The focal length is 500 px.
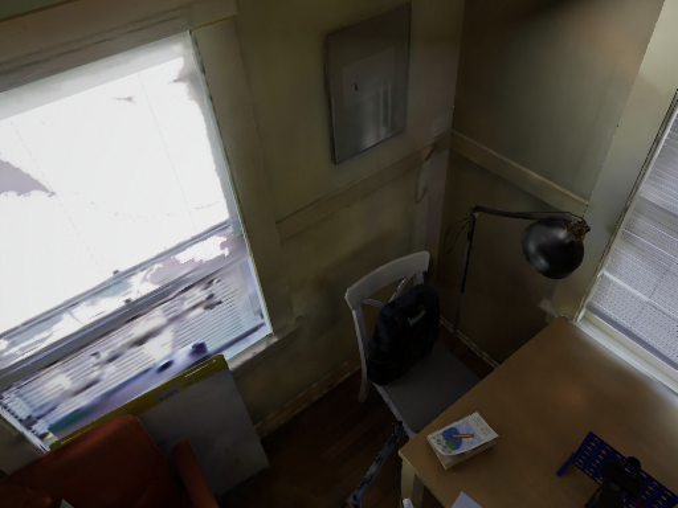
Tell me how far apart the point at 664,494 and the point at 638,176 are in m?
0.91

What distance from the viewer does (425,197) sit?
2.30 m

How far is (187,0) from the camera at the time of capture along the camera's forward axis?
1.17 m

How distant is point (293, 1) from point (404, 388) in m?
1.55

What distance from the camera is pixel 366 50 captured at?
1.59 meters

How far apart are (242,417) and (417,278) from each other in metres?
0.96

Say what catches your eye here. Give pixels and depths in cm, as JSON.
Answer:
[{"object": "backpack", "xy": [405, 331], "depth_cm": 195.4}, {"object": "blue gameboard", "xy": [605, 458], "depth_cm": 146.0}]

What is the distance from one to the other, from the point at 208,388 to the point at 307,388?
0.77 meters

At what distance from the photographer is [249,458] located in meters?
2.30

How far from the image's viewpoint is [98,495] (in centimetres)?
173.7

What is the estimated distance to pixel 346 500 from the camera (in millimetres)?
2319

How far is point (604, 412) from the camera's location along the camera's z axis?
176.4cm

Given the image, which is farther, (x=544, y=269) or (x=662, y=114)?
(x=544, y=269)

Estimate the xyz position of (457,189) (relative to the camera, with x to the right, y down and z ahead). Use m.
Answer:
(0.542, -0.294, 2.290)

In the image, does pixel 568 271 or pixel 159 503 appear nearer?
pixel 568 271

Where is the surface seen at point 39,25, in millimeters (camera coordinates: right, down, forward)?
(-610, -464, 1018)

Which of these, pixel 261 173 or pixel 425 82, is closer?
pixel 261 173

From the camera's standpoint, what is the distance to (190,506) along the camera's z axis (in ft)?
6.30
